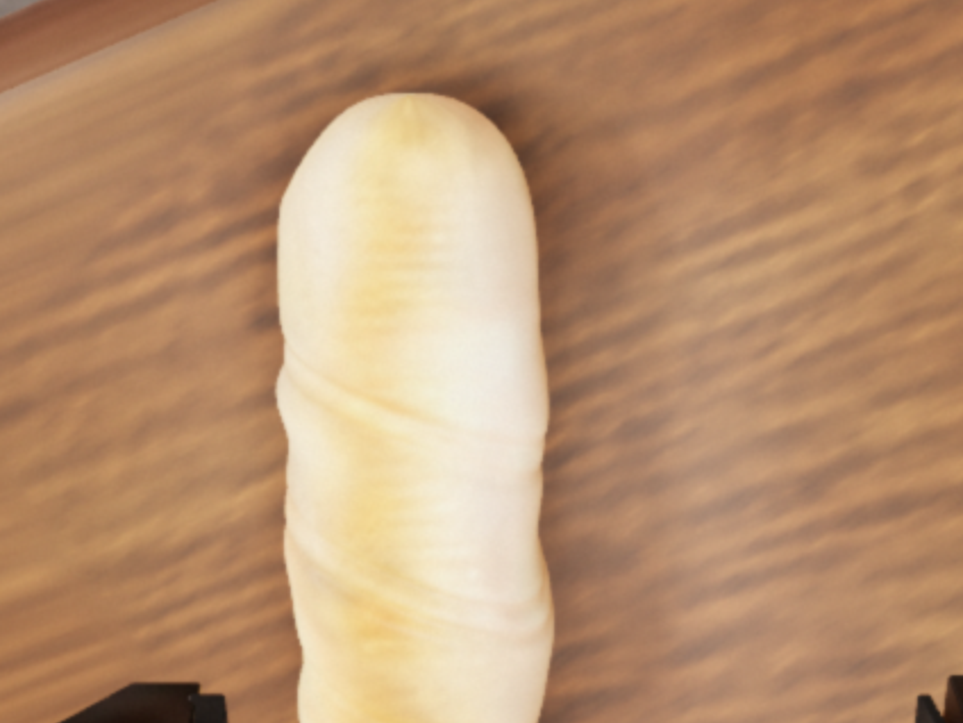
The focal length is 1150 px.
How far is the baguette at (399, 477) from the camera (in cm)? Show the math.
Actual size: about 3.0 cm
Edge pixels: (286, 480), (542, 474)
Apparent size = sqrt((542 - 286)^2 + (480 - 474)^2) = 256 px
Depth = focal length * actual size / apparent size = 1150 * 3.0 / 256 = 13.5 cm
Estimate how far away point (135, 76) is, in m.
0.137
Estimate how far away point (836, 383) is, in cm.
15.1
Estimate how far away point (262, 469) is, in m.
0.154
